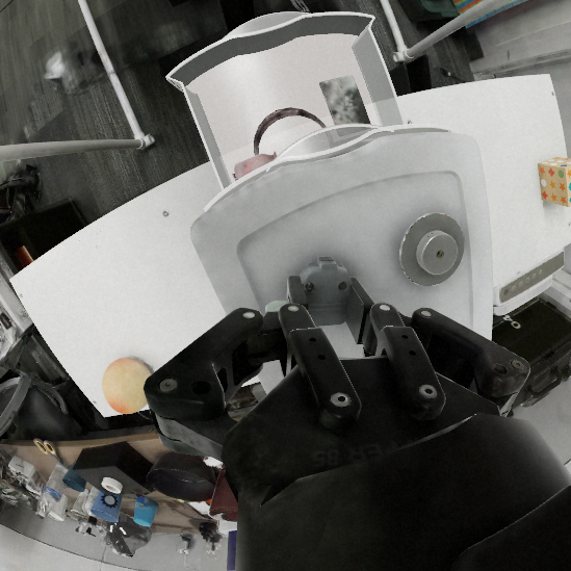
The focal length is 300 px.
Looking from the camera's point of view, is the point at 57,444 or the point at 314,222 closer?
the point at 314,222

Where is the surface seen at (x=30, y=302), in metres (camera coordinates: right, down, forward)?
(-0.394, 0.031, 0.344)

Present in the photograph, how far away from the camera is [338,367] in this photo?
8.3cm

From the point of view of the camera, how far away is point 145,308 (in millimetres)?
358

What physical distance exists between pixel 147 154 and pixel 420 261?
1.12m

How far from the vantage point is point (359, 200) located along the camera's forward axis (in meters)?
0.15

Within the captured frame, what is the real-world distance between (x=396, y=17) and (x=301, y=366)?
136.7 cm

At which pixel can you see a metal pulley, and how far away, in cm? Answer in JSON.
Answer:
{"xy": [436, 236], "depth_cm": 14.6}

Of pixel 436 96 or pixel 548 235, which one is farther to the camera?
pixel 548 235

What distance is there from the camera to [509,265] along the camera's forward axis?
370 millimetres

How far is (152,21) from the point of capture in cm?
74.1

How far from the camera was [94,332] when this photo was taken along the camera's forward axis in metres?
0.37

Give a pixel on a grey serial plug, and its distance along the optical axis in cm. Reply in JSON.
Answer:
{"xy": [325, 294], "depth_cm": 15.6}

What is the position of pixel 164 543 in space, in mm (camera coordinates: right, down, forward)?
(-474, 1062, 826)

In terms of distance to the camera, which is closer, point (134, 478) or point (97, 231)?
point (97, 231)

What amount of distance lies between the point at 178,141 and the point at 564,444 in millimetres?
1828

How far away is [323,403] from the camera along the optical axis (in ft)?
0.23

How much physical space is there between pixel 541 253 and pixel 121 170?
4.252 ft

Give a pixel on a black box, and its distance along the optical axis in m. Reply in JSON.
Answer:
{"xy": [111, 456], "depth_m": 0.543}

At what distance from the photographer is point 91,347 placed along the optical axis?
380 mm
